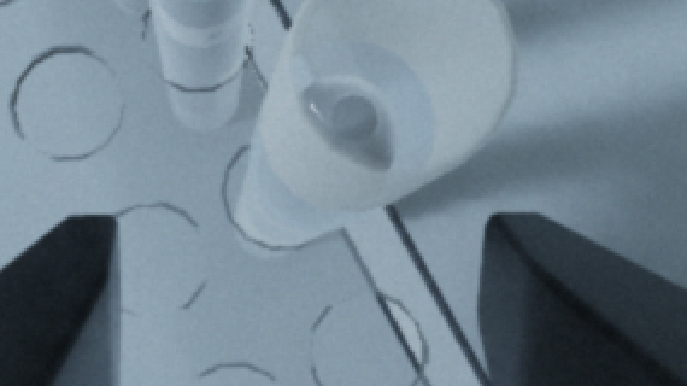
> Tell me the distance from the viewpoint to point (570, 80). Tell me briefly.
Roughly 195mm from the viewpoint.
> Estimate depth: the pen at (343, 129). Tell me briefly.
Roughly 56mm.
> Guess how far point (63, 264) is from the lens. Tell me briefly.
Around 95mm.
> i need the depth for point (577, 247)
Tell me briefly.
I'd say 102mm.
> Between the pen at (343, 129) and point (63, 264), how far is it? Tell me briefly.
Looks like 44mm.
